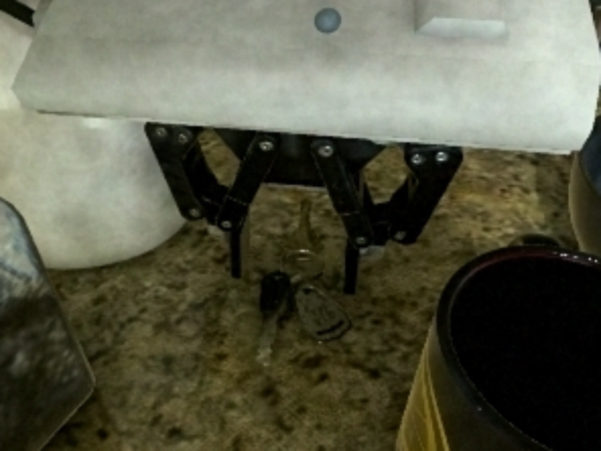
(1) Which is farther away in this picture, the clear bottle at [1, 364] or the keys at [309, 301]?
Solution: the keys
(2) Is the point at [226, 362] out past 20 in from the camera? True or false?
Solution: false
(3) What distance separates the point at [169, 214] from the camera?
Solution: ~12.5 in
